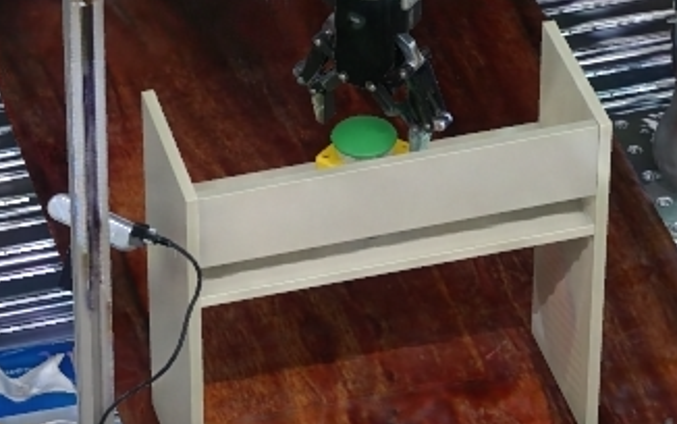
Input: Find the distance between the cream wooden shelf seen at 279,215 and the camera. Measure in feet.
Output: roughly 12.2 ft
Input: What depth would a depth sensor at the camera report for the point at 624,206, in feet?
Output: roughly 14.0 ft
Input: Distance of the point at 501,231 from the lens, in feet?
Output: roughly 12.6 ft
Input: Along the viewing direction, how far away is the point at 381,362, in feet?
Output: roughly 13.4 ft
